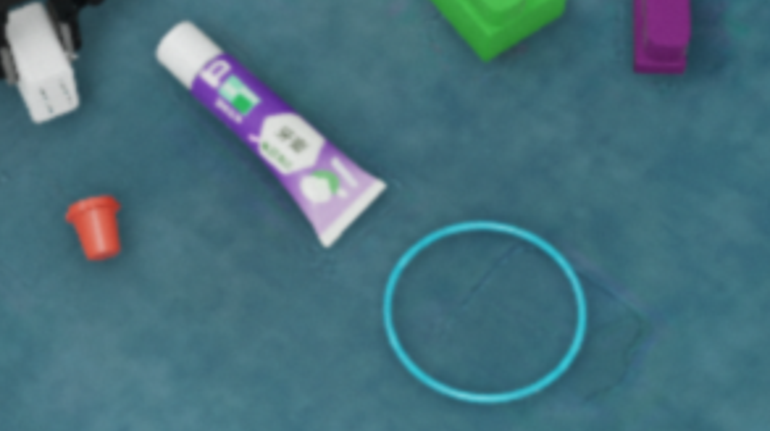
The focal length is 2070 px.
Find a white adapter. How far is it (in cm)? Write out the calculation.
Position in the image: (35, 72)
Edges: (27, 5), (56, 115)
Apparent size = sqrt((56 - 27)**2 + (115 - 5)**2) = 114 px
Physical size ~ 6.8 cm
Distance = focal length * physical size / apparent size = 2070 * 6.8 / 114 = 123.5 cm
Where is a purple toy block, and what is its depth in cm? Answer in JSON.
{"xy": [666, 40], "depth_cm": 125.6}
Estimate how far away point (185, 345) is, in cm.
122.5
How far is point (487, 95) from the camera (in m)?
1.282
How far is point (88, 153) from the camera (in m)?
1.283
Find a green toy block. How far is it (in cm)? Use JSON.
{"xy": [490, 1], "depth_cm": 125.1}
